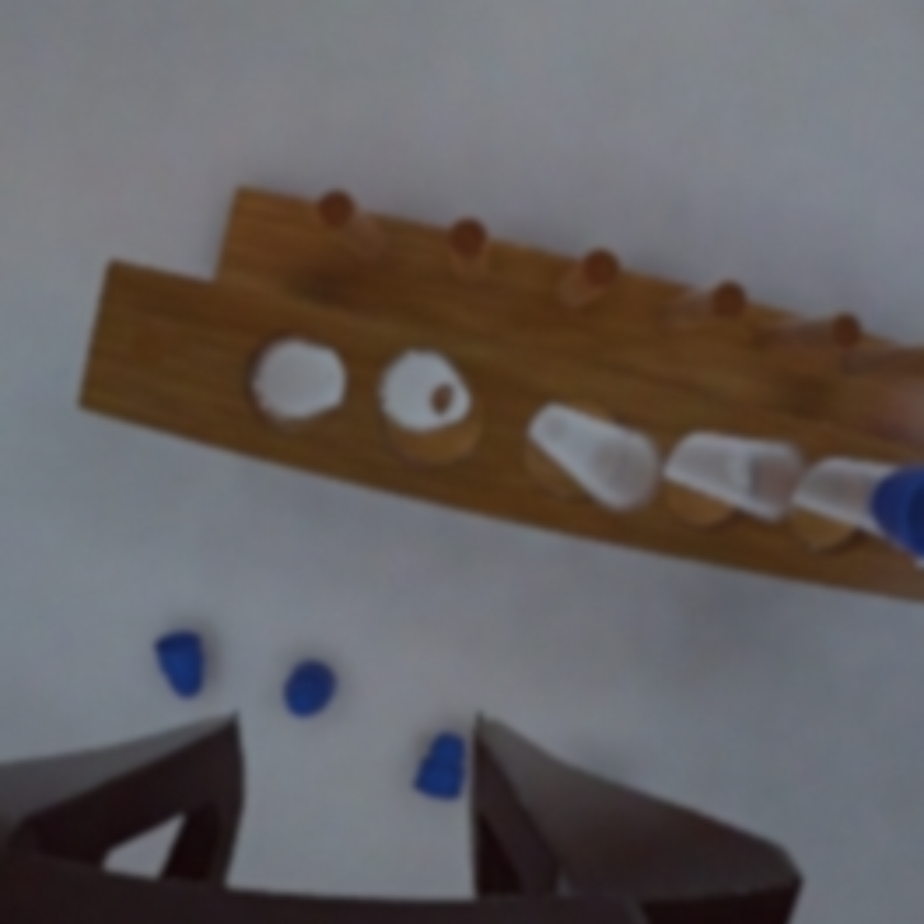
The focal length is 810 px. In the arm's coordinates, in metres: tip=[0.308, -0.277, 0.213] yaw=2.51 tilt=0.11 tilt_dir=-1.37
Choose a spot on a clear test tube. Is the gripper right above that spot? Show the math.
Clear test tube: pixel (778, 484)
Where the gripper would land: (417, 570)
Error right in the image ≈ 0.077 m
Error up in the image ≈ 0.040 m
Image right, in the arm's axes = (cos(yaw), sin(yaw)) = (cos(2.51), sin(2.51)) = (-0.807, 0.590)
Image up, in the arm's axes = (-sin(yaw), cos(yaw)) = (-0.590, -0.807)
Move = error right × image right + error up × image up = 0.077 × (-0.807, 0.590) + 0.040 × (-0.590, -0.807) = (-0.086, 0.013) m
Goal = tip + move = (0.308, -0.277) + (-0.086, 0.013) = (0.222, -0.264) m
Length of the move = √((-0.086)² + 0.013²) = 0.087 m
Lined up (within 0.02 m)? 0.087 ≥ 0.02, so no
